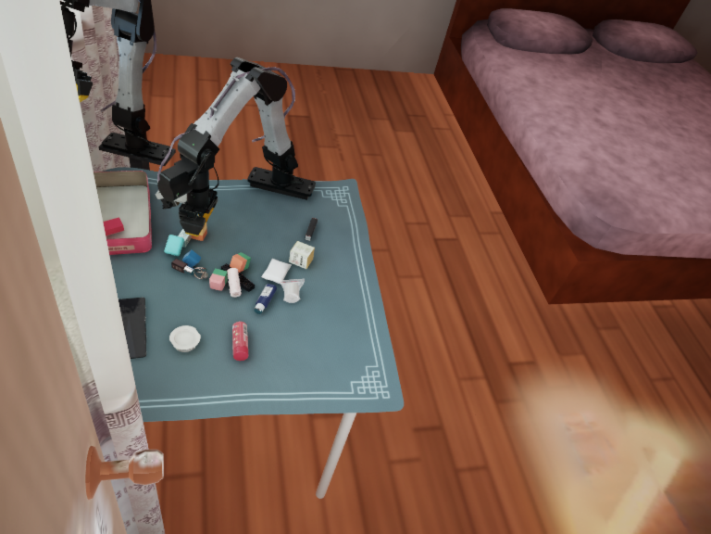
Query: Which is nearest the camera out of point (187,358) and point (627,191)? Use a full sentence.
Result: Of point (187,358) and point (627,191), the camera is closer to point (187,358).
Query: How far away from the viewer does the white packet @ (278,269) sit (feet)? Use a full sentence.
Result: From the lens, the white packet @ (278,269) is about 5.0 ft away.
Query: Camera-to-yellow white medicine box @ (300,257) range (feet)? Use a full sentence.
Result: The yellow white medicine box @ (300,257) has a depth from the camera of 5.1 ft.
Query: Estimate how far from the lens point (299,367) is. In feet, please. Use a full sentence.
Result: From where the picture was taken, point (299,367) is about 4.4 ft away.
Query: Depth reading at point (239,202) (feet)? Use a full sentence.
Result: Relative to the camera, point (239,202) sits at a depth of 5.6 ft.
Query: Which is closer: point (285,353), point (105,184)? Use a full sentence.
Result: Of point (285,353) and point (105,184), the one in front from the camera's view is point (285,353).
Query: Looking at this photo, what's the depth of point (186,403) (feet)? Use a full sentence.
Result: Judging by eye, point (186,403) is 4.0 ft from the camera.
